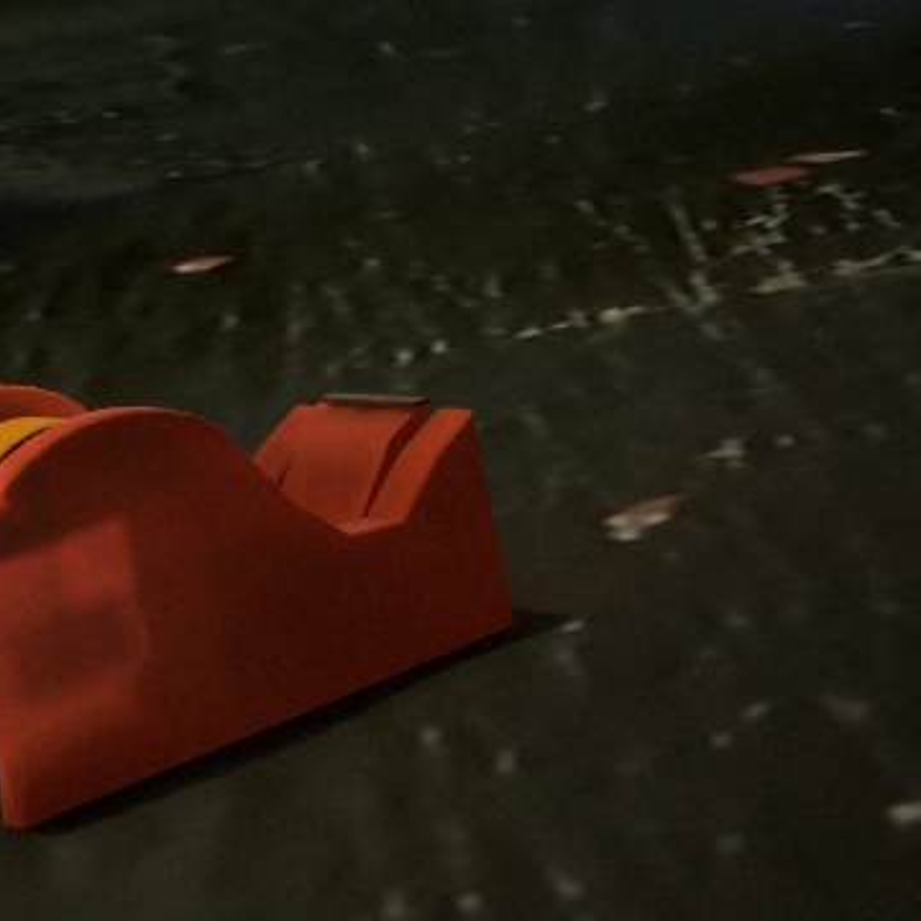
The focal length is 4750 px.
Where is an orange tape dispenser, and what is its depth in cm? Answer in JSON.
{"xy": [121, 605], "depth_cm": 62.0}
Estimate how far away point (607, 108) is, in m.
1.08
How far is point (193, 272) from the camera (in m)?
0.98
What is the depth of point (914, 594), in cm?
63.9
